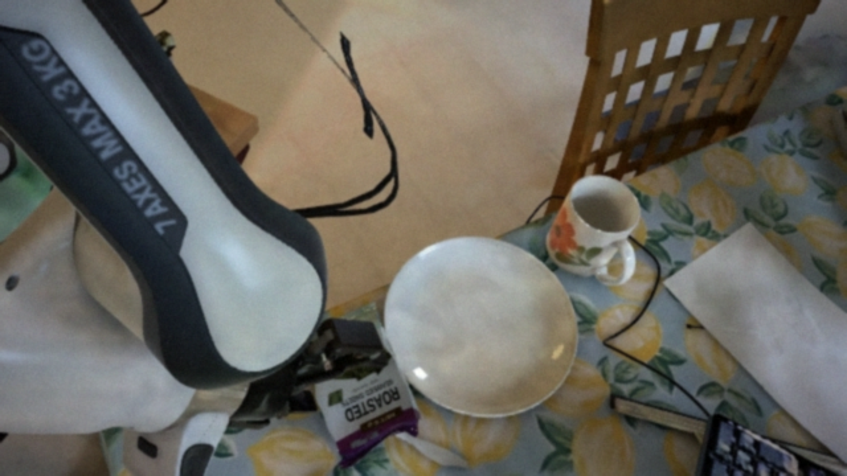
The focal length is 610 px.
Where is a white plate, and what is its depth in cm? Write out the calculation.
Position in the image: (523, 333)
Endpoints: (443, 240), (521, 412)
Size in the image = sqrt((521 - 443)**2 + (412 - 240)**2) = 189 px
Physical size ~ 21.6 cm
Depth = focal length * physical size / size in the image = 610 * 21.6 / 189 = 69.7 cm
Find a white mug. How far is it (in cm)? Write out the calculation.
Position in the image: (602, 225)
Endpoints: (583, 276), (613, 178)
Size in the image = sqrt((613 - 583)**2 + (276 - 178)**2) = 102 px
Physical size ~ 12.3 cm
Depth = focal length * physical size / size in the image = 610 * 12.3 / 102 = 73.6 cm
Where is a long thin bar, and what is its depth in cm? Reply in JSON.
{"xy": [670, 419], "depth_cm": 65.2}
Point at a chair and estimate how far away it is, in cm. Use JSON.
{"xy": [617, 32], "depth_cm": 78.6}
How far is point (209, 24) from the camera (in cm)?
204.4
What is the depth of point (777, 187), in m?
0.871
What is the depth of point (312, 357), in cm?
48.8
